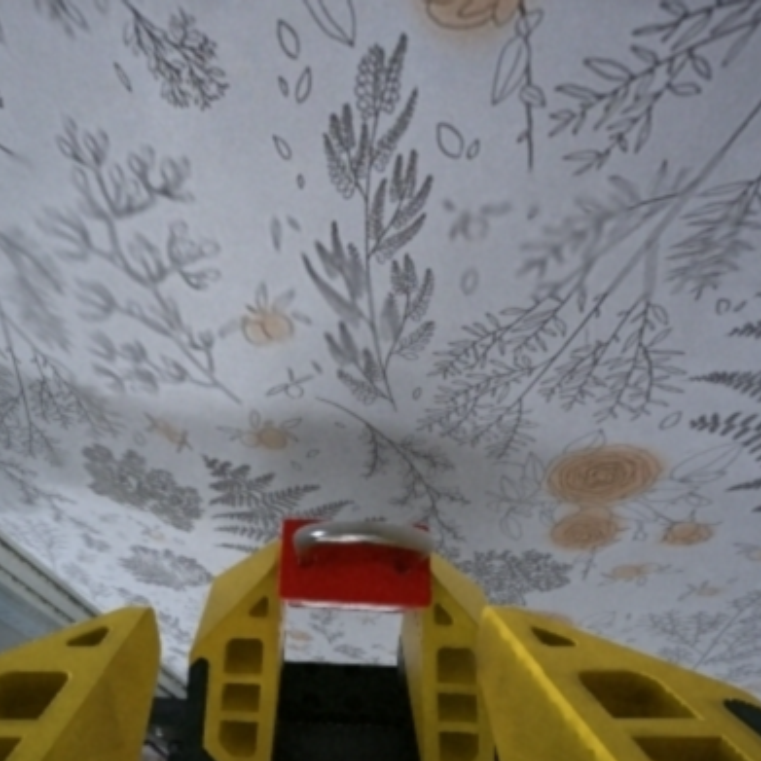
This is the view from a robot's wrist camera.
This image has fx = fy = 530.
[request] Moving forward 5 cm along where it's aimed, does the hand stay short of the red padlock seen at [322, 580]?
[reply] no
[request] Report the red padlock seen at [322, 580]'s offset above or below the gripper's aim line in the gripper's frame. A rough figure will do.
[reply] down 2 cm
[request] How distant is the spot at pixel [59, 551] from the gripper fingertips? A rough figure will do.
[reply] approx. 29 cm
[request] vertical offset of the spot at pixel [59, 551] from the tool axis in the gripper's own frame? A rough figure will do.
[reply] down 15 cm
